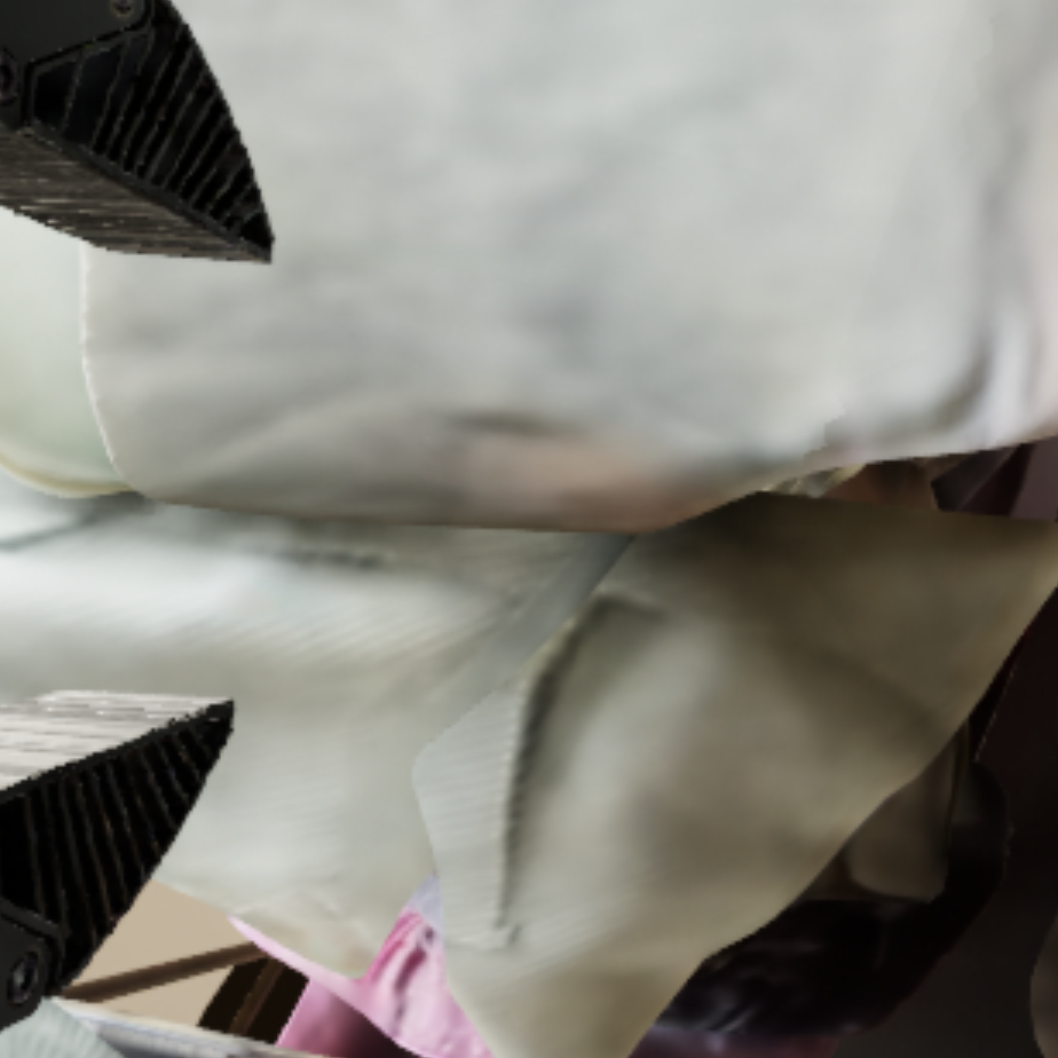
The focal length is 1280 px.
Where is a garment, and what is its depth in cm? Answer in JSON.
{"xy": [712, 778], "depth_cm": 24.2}
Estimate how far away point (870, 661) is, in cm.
24.2
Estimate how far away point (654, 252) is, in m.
0.23
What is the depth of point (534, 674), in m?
0.24
